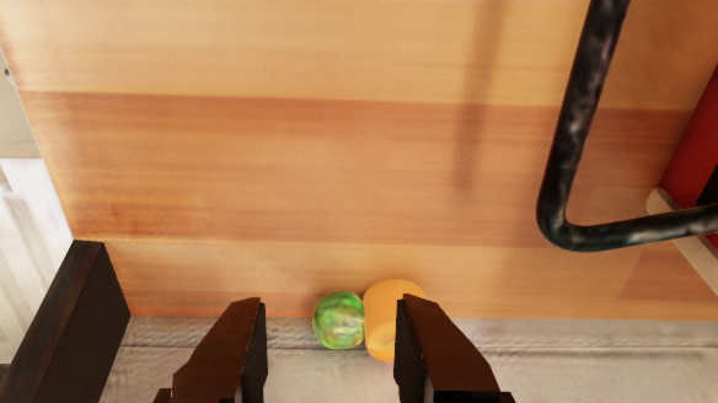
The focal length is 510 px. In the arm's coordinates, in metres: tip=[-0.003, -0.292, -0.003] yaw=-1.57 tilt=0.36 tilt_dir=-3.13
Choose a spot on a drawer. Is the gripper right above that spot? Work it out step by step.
Drawer: pixel (696, 184)
Where the gripper would land: (329, 212)
Offset right in the image ≈ 0.121 m
Offset up in the image ≈ 0.025 m
Image right, in the arm's axes = (cos(yaw), sin(yaw)) = (cos(-1.57), sin(-1.57)) = (0.001, -1.000)
Image up, in the arm's axes = (-sin(yaw), cos(yaw)) = (1.000, 0.001)
Move = offset right · image right + offset up · image up = 0.121 · (0.001, -1.000) + 0.025 · (1.000, 0.001) = (0.025, -0.121) m
Target = tip + move = (-0.003, -0.292) + (0.025, -0.121) = (0.022, -0.413) m
Length of the move = √(0.025² + (-0.121)²) = 0.124 m
Lined up (within 0.02 m)? 0.124 ≥ 0.02, so no
